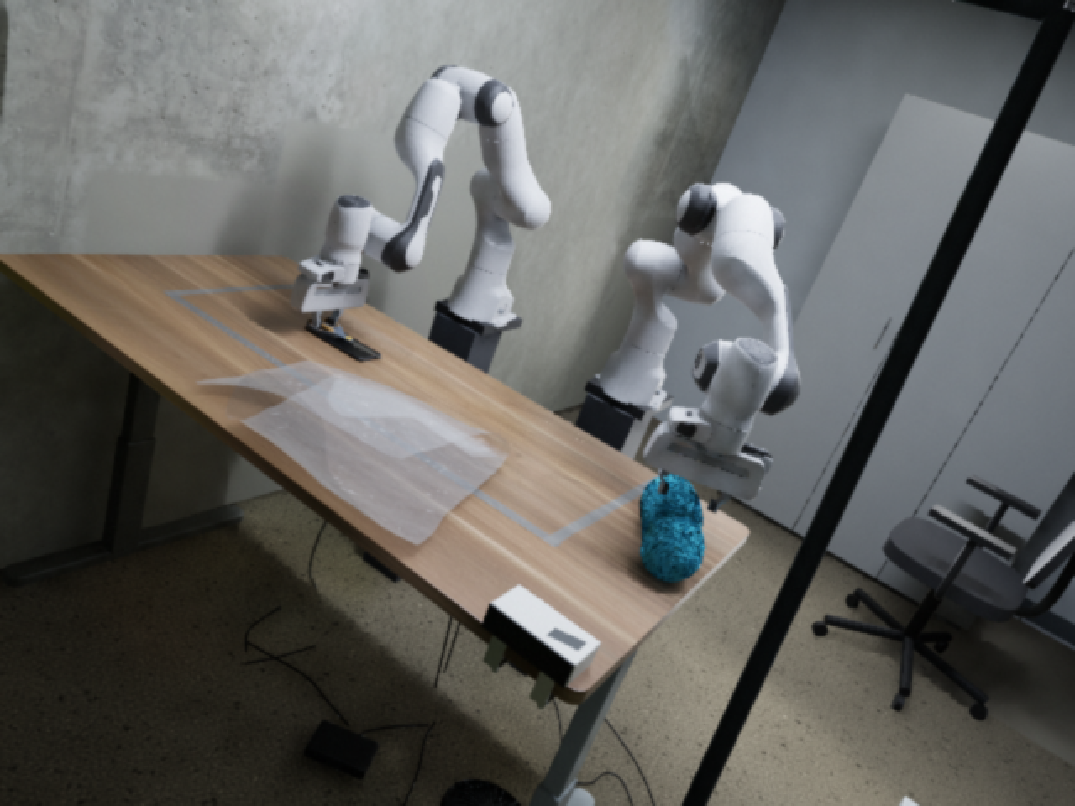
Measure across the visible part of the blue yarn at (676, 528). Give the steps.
Real size ~ 10.2 cm
Edges: (641, 528), (701, 528)
Size in pixels = 701 - 641 = 60 px
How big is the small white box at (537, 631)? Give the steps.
Real size ~ 14.8 cm
Edges: (495, 600), (586, 668)
Size in pixels = sqrt((586 - 495)**2 + (668 - 600)**2) = 114 px
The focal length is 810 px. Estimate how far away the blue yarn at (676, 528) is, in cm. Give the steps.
Depth = focal length * real size / size in pixels = 810 * 10.2 / 60 = 137.7 cm
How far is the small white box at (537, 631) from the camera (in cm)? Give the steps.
Depth = focal length * real size / size in pixels = 810 * 14.8 / 114 = 105.2 cm
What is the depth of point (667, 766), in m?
2.173
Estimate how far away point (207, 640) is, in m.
2.042
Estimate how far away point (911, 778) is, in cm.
246.2
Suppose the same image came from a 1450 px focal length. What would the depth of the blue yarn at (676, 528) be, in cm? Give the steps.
Depth = focal length * real size / size in pixels = 1450 * 10.2 / 60 = 246.5 cm
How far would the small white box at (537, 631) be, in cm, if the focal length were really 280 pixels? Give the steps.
Depth = focal length * real size / size in pixels = 280 * 14.8 / 114 = 36.4 cm
